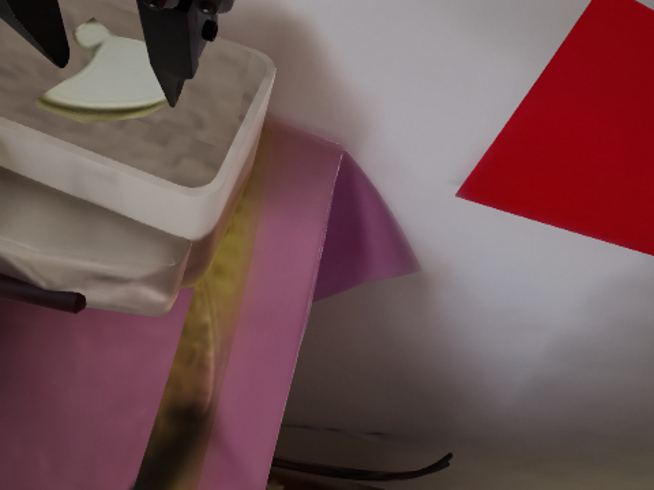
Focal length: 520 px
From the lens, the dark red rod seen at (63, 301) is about 169 mm away.
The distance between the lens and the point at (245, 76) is 199 mm.
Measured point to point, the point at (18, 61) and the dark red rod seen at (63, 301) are 115 mm apart.
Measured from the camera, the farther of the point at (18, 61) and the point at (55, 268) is the point at (18, 61).
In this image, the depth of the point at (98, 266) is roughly 157 mm.
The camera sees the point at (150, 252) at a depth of 158 mm.
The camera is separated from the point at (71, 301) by 169 mm.
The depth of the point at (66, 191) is 160 mm.
